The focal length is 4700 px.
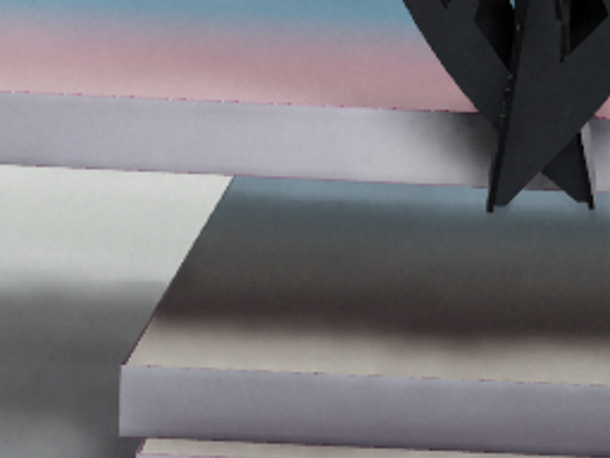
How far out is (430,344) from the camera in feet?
1.638

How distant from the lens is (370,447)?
1.569 ft

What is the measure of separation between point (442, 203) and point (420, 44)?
0.270ft

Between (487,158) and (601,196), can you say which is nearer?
(487,158)

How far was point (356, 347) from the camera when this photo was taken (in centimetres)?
49.6

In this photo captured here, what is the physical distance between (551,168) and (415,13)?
0.072 ft

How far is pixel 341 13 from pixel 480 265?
3.9 centimetres

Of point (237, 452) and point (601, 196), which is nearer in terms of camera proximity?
point (237, 452)

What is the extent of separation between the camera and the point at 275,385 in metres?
0.478

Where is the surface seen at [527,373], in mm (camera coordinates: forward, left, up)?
(482, -23, -15)

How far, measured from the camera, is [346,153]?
1.523 ft

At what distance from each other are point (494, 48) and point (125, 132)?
0.041m

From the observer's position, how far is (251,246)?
57.1 cm

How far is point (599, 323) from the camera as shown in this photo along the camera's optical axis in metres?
0.519

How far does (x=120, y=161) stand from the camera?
466mm

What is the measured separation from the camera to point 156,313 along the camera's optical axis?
0.514 meters

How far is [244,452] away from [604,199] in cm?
16.4

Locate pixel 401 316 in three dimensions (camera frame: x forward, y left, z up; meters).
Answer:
(0.519, -0.011, -0.010)

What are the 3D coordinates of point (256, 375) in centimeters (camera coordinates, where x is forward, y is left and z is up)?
(47.8, 0.5, -1.5)
